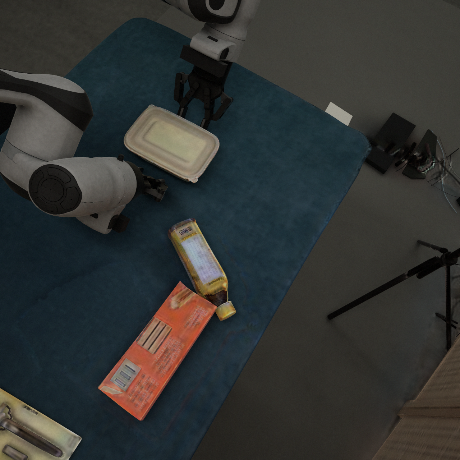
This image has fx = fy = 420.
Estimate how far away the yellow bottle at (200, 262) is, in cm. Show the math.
True span ≈ 6.3 cm
Endpoints: (186, 270), (214, 256)
Span in the image = √((214 - 186)² + (270 - 256)²) = 31 px
Distance = focal length · true span / span in the image = 420 · 6.3 / 31 = 85.4 cm
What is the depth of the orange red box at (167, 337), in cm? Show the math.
True span ≈ 22.6 cm
Endpoints: (119, 405), (198, 294)
Span in the image = √((198 - 119)² + (405 - 294)²) = 136 px
Distance = focal length · true span / span in the image = 420 · 22.6 / 136 = 69.8 cm
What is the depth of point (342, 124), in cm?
103.4
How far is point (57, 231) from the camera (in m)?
0.85
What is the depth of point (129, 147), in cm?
88.4
